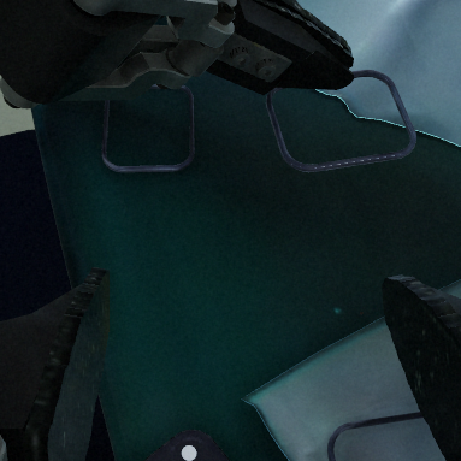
teleop check: sideways distance from claw to the dark frame ring at (342, 164)?
=> 36 millimetres right
How much left-right adjustment before the fingers are lined up with the spot at pixel (397, 460)?
=> 50 millimetres right
To center the gripper's aim on the spot at pixel (397, 460), which vertical direction in the camera picture?
=> down
